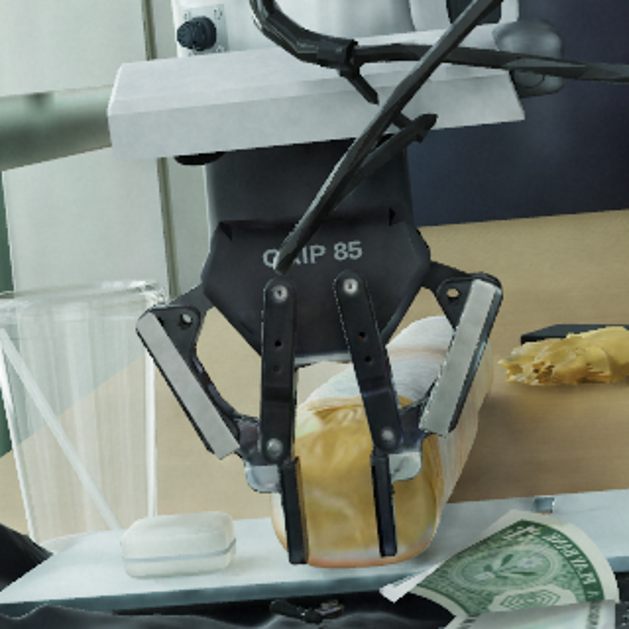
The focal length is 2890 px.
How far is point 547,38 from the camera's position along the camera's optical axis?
957 mm

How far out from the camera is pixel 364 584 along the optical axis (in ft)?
3.646

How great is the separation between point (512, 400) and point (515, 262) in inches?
45.95

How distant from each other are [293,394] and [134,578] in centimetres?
14.5

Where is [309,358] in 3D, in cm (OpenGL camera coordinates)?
(-0.2, -1.6, -105.7)

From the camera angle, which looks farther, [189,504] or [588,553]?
[189,504]

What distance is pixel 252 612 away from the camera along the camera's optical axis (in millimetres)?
1125

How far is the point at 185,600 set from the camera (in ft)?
3.679

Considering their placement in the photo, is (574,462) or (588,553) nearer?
(588,553)

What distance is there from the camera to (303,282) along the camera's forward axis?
105.3cm

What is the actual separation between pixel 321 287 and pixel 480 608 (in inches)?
5.11

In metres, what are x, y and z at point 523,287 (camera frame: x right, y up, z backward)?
(0.195, 0.025, -2.711)

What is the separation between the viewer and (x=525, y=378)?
1.934m

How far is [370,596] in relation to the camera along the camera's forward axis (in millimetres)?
1121

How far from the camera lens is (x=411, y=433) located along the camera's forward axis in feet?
3.478

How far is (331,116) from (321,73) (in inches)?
0.58
